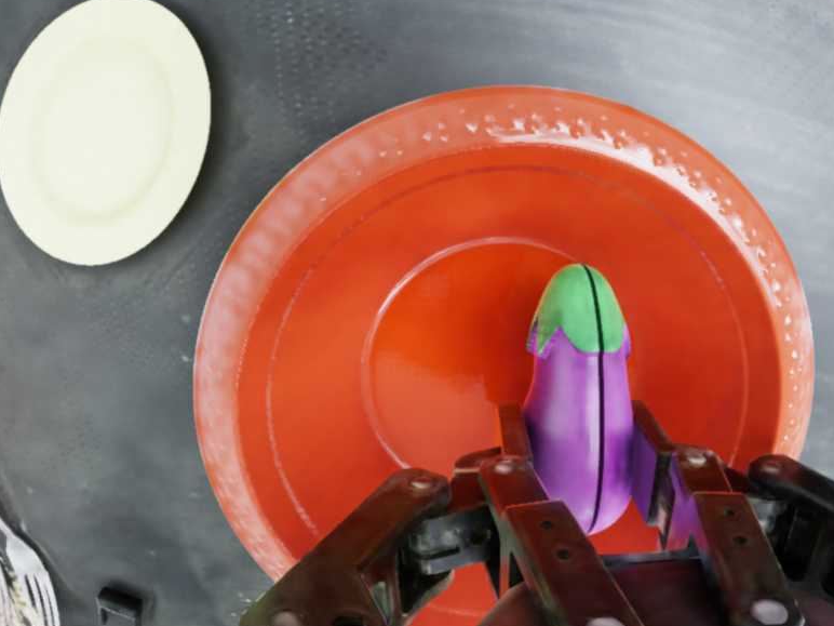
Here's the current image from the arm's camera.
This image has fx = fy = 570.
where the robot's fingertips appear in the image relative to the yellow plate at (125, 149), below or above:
below
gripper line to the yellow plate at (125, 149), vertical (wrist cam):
up: 9.3 centimetres
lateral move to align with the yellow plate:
left: 14.7 centimetres
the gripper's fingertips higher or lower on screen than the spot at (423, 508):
higher
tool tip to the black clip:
21.4 centimetres
